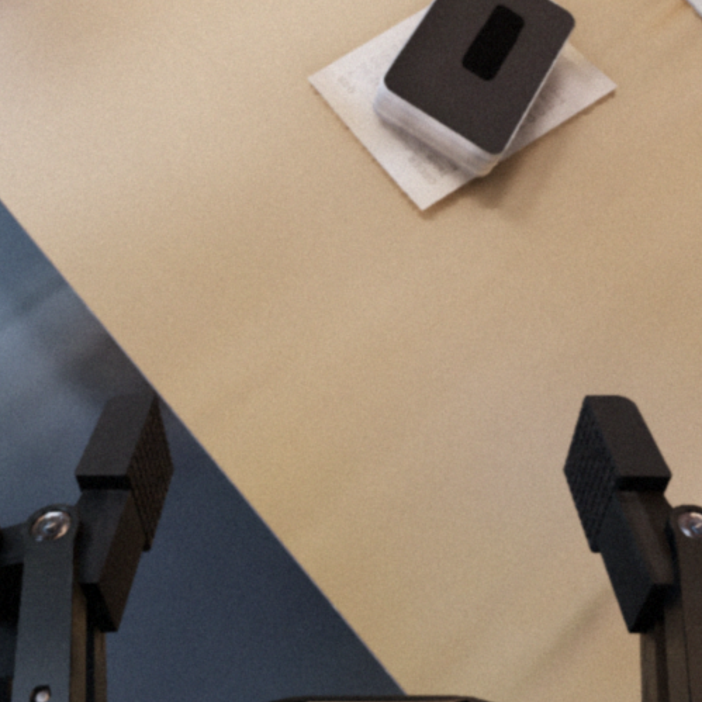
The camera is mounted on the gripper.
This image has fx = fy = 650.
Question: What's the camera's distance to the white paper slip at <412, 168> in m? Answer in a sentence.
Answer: The camera sees the white paper slip at <412, 168> at a depth of 0.277 meters.

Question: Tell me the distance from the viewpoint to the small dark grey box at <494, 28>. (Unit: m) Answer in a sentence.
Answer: From the lens, the small dark grey box at <494, 28> is about 0.281 meters away.

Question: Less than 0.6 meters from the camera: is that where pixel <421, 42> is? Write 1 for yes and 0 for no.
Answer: 1

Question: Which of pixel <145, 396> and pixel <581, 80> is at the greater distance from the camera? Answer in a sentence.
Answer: Measured from the camera, the farther of pixel <145, 396> and pixel <581, 80> is pixel <581, 80>.

